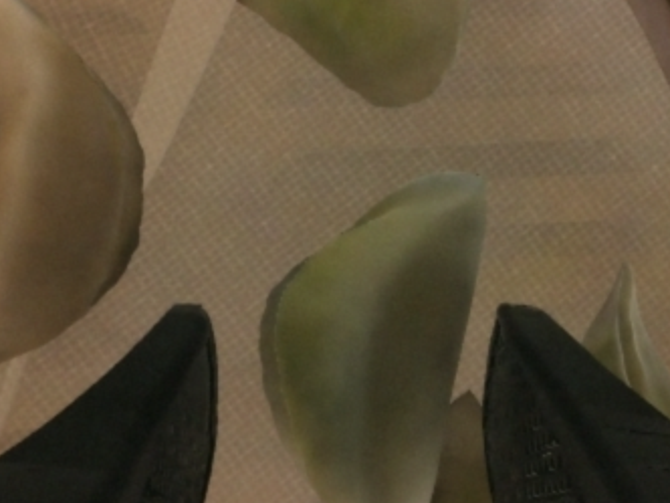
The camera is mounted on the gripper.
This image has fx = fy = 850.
In this picture, how far from the camera is the greyish brown dumpling located at (13, 255)? A rough figure will do.
roughly 5 inches

I'd like the distance from the camera to the point at (344, 423). A rough figure will do.
roughly 4 inches

Depth check: is the point at (128, 116) in front of the point at (664, 423) from the camera's point of view?
no

Can you tell me which is farther away, the point at (598, 501) or the point at (503, 386)?
the point at (503, 386)

